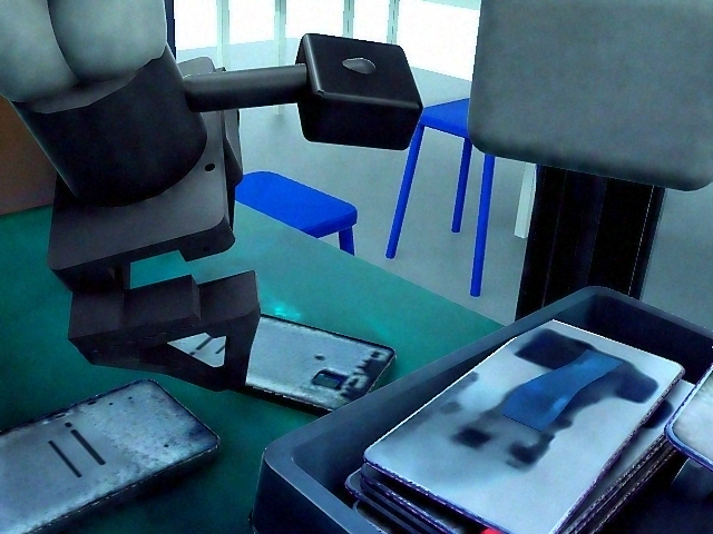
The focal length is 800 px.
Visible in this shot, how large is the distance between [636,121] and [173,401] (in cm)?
32.6

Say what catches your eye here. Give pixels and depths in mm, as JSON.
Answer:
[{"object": "phone screen panel", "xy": [527, 428], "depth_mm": 324}]

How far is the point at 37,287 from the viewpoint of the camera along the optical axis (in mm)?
554

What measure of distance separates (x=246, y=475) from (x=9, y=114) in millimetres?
402

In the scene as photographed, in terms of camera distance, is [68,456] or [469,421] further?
[68,456]

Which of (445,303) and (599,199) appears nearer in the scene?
(445,303)

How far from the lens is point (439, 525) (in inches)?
11.13

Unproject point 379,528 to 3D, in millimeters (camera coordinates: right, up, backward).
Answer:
(9, -98, -301)

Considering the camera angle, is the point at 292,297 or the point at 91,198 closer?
the point at 91,198

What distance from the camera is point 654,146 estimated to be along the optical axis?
0.503m

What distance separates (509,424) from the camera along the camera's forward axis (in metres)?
0.326

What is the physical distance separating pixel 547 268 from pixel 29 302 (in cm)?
41.1

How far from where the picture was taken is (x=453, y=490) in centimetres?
28.6

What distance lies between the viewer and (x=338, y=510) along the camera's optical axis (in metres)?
0.278

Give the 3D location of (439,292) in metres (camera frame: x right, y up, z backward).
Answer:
(0.231, -0.070, -2.237)

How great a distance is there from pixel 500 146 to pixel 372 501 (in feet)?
1.014

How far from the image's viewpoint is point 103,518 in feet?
1.185

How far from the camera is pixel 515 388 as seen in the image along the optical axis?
35.2 centimetres
